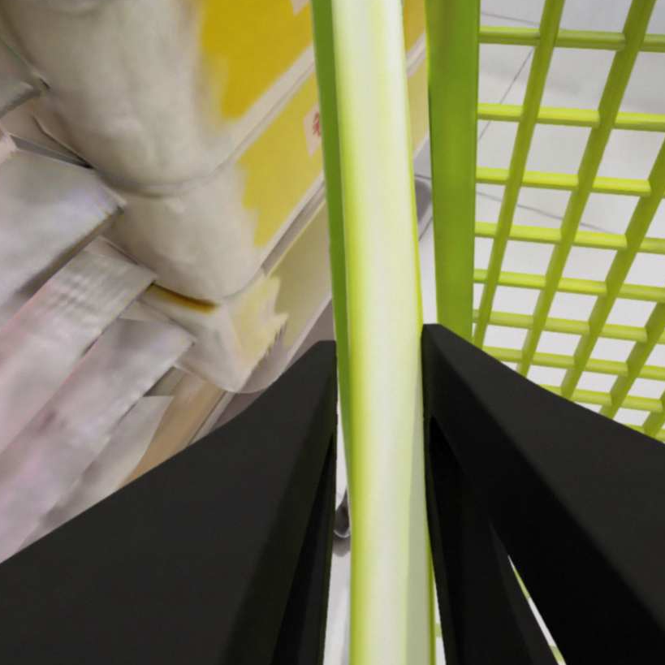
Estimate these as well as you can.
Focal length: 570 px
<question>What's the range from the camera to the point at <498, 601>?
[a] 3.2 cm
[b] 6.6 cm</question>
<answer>b</answer>
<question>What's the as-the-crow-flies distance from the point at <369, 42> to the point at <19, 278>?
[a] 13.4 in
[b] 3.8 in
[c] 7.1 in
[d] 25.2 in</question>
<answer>a</answer>
